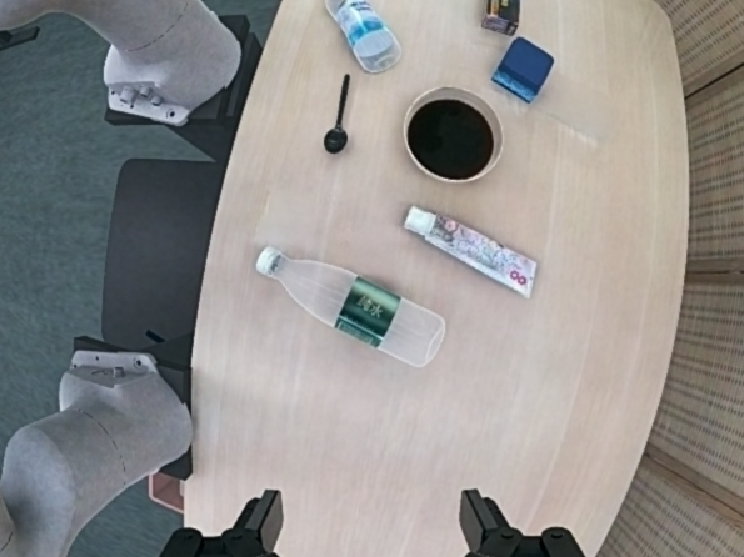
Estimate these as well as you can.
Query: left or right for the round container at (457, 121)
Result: Right, as far as I can tell.
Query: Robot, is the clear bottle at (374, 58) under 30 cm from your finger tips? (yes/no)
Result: No
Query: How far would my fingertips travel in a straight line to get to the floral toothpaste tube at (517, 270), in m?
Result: It measures 0.351 m.
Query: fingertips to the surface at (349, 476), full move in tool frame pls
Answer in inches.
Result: Move 1.1 in left, 5.9 in down and 11.8 in forward.
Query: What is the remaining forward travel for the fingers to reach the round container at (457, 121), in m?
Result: About 0.244 m along the axis.
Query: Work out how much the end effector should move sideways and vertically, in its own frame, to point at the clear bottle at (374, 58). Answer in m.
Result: Move 0.005 m right and 0.382 m up.
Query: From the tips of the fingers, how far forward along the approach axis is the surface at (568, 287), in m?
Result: Still 0.286 m.
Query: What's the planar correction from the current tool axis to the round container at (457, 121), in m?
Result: Go 0.104 m right and 0.303 m up.
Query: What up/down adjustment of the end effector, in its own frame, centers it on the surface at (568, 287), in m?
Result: It's 0.100 m up.
